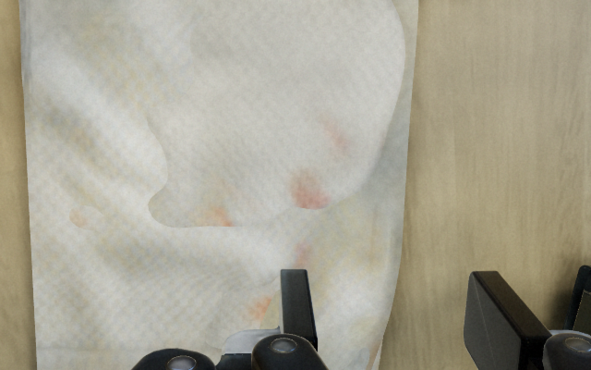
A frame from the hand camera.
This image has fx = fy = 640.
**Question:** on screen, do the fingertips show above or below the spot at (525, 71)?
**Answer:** below

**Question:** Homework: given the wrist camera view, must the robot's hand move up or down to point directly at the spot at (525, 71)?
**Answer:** up

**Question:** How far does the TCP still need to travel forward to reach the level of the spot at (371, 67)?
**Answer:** about 11.0cm

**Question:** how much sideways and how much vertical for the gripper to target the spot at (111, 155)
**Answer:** 9.0cm left / 1.9cm up

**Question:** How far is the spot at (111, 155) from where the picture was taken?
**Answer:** about 24.6cm

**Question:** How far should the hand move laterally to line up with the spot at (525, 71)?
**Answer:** 8.3cm right

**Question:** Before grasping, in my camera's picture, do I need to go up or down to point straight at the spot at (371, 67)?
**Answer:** up

